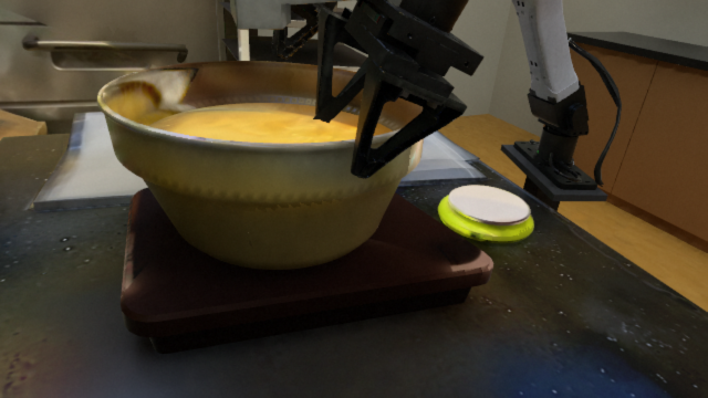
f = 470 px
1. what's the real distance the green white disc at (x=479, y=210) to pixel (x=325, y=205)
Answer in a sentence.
Going straight from the green white disc at (x=479, y=210) to pixel (x=325, y=205) covers 33.5 centimeters.
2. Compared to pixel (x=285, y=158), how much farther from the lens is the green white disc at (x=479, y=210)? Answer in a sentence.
From the camera, the green white disc at (x=479, y=210) is more distant than pixel (x=285, y=158) by 31.7 centimeters.
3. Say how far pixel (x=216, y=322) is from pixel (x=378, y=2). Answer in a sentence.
In the real scene, pixel (x=216, y=322) and pixel (x=378, y=2) are separated by 29.1 centimeters, point to point.
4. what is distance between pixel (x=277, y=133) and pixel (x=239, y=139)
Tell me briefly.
The estimated distance from pixel (x=239, y=139) to pixel (x=277, y=133) is 4.4 centimeters.
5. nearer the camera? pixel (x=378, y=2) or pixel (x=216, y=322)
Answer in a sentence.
Pixel (x=378, y=2) and pixel (x=216, y=322) differ in depth, and the closer of them is pixel (x=378, y=2).
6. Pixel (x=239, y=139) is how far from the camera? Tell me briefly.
Along the camera's viewing axis, pixel (x=239, y=139) is 47.4 centimeters out.
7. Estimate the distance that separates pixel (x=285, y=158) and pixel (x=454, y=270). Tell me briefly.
The estimated distance from pixel (x=454, y=270) to pixel (x=285, y=158) is 22.6 centimeters.
